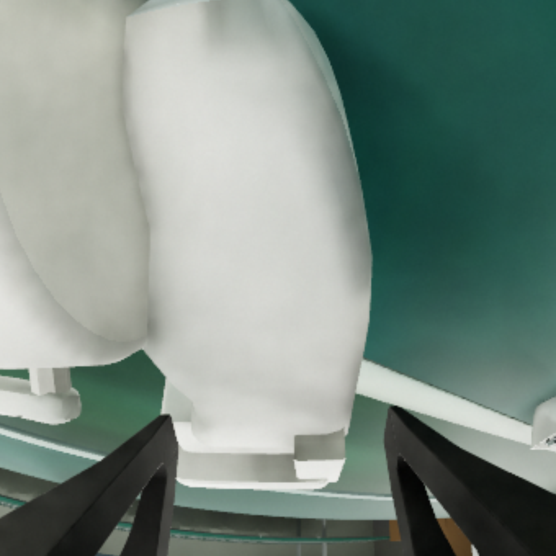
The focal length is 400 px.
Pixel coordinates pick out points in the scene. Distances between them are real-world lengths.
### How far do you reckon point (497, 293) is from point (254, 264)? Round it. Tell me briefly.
Straight line: 0.18 m.

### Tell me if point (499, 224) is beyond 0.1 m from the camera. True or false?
True

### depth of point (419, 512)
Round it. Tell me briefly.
Point (419, 512) sits about 0.09 m away.

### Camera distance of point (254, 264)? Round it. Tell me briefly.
0.07 m from the camera.

